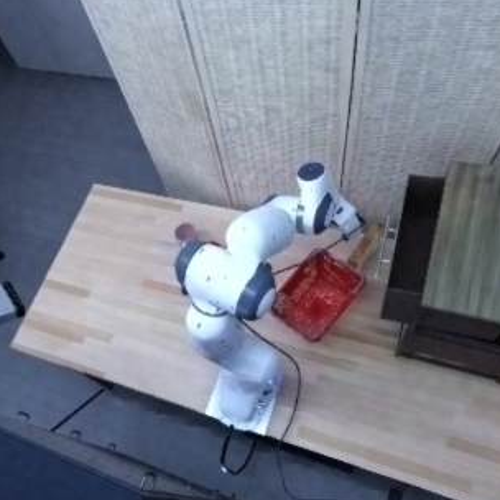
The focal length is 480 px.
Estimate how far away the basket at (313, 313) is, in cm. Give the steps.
Physical size ≈ 28.2 cm
Edges: (289, 328), (342, 261)
Size in the image = √((342 - 289)² + (328 - 261)²) = 85 px
Distance from the camera = focal length · physical size / size in the image = 480 · 28.2 / 85 = 159.2 cm
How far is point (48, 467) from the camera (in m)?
0.836
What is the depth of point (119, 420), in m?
2.388
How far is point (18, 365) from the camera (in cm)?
263.7
